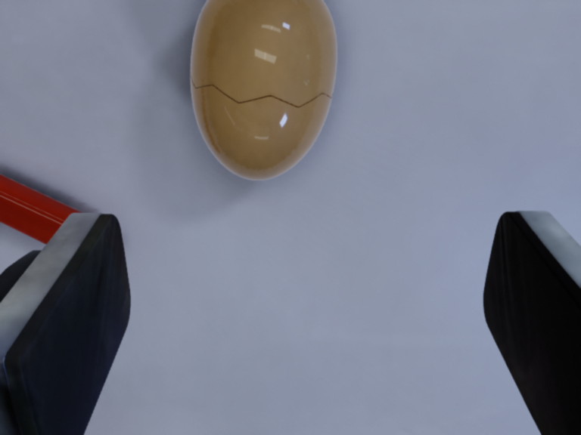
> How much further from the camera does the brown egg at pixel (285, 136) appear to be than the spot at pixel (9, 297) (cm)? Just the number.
10.0
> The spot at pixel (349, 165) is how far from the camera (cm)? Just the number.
21.8
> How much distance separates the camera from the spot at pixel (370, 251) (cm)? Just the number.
23.6
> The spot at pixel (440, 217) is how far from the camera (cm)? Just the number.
22.9
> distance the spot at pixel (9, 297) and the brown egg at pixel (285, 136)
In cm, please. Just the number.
11.0
